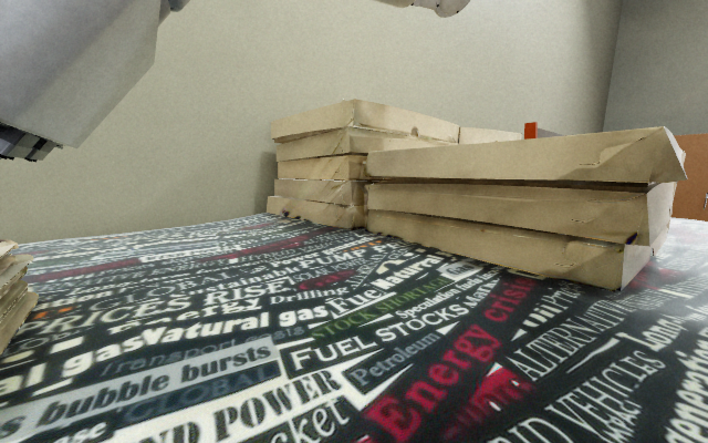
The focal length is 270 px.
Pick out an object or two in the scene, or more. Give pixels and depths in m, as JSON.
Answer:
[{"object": "brown pizza box", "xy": [624, 154], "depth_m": 0.206}]

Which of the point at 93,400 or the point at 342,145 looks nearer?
the point at 93,400

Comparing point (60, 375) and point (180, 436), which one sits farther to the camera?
point (60, 375)

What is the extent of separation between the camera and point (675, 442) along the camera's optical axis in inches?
4.54

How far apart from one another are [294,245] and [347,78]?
25.17 inches

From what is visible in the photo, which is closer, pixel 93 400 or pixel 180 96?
pixel 93 400

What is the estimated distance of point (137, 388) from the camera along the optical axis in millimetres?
153

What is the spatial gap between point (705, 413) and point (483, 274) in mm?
161

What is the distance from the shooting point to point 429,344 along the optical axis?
18.5 centimetres

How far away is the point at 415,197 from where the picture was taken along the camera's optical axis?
376mm

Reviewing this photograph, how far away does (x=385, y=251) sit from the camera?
36.4 centimetres

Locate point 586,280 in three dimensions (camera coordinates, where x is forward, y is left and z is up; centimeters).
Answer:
(23.5, -20.1, -5.1)

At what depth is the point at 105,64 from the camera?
0.134 m

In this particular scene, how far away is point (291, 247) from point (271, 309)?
0.595ft

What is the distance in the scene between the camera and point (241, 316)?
0.225 metres

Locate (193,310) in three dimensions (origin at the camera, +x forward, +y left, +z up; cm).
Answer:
(23.5, 13.9, -7.7)

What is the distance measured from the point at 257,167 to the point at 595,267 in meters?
0.682

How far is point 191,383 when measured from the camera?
6.14 inches
